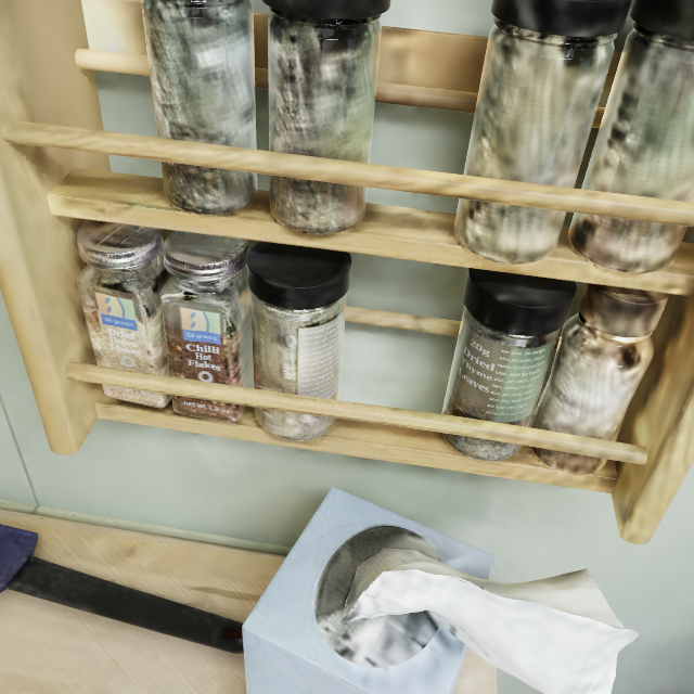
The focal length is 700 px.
Is the white tissue @ (569, 652) out past 20 centimetres from the camera?
yep

Pick the farther one: the point at (531, 99) or the blue tissue box @ (381, 653).
The blue tissue box @ (381, 653) is the more distant one.

Can you tell how far the point at (213, 292) is from the camera?
Looks like 34.4 centimetres.

Let me check the distance from the point at (531, 99) to the blue tissue box @ (381, 653).
Around 27.8 centimetres, point to point.

Need depth of the point at (222, 395) from the camera.
About 35.5 centimetres.

